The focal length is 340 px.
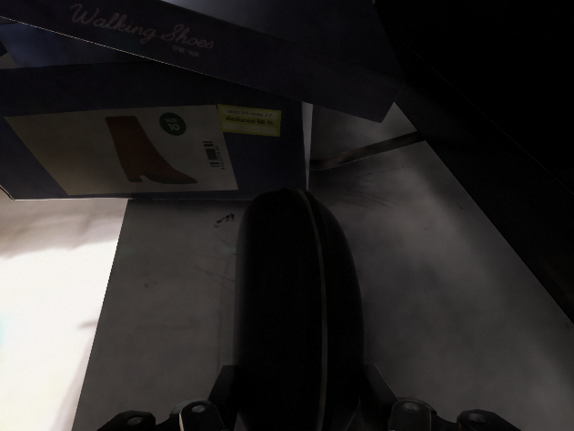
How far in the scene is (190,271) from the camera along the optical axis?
24.2cm

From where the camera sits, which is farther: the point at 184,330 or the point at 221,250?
the point at 221,250

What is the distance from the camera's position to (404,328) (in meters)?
0.211

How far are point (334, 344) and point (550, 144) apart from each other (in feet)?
0.509

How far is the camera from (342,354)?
5.68 inches

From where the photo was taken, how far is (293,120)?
0.727 ft

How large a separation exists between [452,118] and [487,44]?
0.171ft

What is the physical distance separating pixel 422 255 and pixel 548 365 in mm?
94

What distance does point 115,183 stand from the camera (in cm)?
27.8

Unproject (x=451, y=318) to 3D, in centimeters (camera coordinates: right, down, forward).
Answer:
(10.5, 6.5, 21.5)

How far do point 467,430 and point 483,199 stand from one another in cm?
16.9

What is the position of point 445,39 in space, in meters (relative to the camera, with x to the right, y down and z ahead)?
(0.119, -0.132, 0.254)

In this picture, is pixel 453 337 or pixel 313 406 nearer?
pixel 313 406

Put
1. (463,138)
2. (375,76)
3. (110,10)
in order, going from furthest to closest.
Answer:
(463,138), (375,76), (110,10)

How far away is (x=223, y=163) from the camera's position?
0.828ft

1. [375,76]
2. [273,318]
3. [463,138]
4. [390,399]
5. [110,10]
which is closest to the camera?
[390,399]

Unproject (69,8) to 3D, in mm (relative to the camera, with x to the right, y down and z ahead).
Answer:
(-110, -105, 172)

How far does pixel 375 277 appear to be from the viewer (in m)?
0.237

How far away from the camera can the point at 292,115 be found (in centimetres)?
21.9

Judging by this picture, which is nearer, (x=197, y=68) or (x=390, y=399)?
(x=390, y=399)

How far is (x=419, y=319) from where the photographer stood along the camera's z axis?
0.215m

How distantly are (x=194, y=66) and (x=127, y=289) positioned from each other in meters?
0.152

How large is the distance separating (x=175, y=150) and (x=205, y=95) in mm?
54
